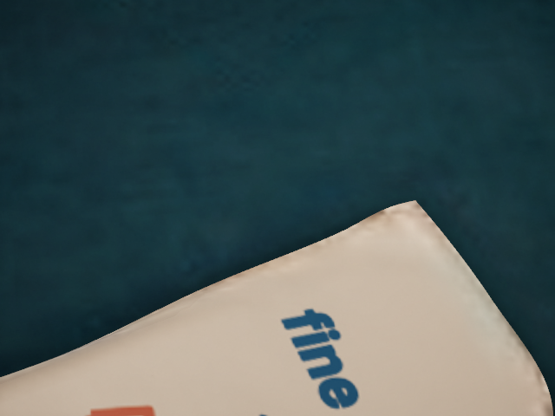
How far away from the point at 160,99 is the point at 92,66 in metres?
0.027

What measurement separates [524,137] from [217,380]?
0.513 ft

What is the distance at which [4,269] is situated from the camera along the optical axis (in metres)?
0.518

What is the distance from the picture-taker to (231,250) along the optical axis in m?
0.528

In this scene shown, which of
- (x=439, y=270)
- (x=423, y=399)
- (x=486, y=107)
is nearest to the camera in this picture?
(x=423, y=399)

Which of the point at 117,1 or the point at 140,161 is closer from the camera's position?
the point at 140,161

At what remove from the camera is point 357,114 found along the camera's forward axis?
56.1 cm

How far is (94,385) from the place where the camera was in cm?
45.9

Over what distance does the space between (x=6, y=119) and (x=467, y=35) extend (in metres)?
0.166

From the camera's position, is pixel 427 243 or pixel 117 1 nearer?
pixel 427 243

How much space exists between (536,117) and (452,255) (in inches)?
2.72

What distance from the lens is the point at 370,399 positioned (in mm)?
482

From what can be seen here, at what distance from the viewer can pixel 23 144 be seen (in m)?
0.545

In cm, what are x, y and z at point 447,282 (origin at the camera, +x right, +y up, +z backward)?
(5.4, -2.4, -52.1)

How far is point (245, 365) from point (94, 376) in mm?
45

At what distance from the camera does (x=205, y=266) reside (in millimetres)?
524

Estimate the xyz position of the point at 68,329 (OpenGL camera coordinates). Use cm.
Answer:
(-6.5, -3.8, -50.8)

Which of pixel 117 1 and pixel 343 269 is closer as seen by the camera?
pixel 343 269

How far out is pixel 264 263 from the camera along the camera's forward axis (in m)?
0.526

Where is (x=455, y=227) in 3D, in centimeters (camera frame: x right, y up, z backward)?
(5.9, -0.6, -53.9)

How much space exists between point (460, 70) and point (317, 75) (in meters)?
0.051

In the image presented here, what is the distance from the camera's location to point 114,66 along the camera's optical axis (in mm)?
565

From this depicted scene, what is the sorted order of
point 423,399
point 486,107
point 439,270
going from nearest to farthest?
point 423,399 → point 439,270 → point 486,107
